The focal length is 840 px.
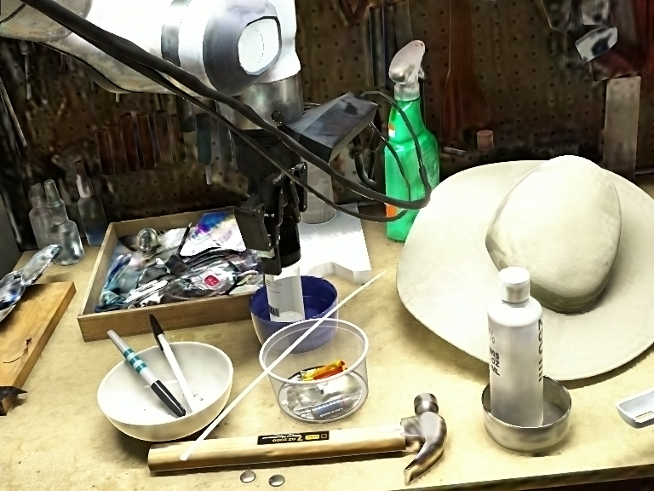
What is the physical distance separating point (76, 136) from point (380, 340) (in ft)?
1.908

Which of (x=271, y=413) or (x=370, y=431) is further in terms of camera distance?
(x=271, y=413)

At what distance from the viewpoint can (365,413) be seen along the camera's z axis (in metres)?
0.887

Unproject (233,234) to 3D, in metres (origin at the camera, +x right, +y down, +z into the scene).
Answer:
(-0.134, -0.015, 1.210)

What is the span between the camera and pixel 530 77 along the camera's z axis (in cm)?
124.0

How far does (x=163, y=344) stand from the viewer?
3.097 feet

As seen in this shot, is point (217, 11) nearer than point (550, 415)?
Yes

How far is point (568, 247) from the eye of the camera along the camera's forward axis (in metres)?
0.940

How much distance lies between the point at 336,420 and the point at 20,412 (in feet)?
1.204

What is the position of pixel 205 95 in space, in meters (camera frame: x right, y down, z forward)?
(-0.083, -0.103, 0.577)

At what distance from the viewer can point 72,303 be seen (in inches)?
45.67

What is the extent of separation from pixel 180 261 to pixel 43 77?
344mm

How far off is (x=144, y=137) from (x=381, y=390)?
1.845ft

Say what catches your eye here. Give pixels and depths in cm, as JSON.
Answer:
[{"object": "white bottle", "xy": [510, 372], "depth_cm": 78.8}, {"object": "hammer", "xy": [283, 447], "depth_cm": 82.5}, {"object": "white stick", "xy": [266, 372], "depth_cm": 86.2}]

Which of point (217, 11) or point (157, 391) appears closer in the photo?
point (217, 11)

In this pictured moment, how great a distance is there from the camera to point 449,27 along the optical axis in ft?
3.944

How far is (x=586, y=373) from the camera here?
2.897 feet

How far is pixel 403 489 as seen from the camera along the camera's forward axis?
30.99 inches
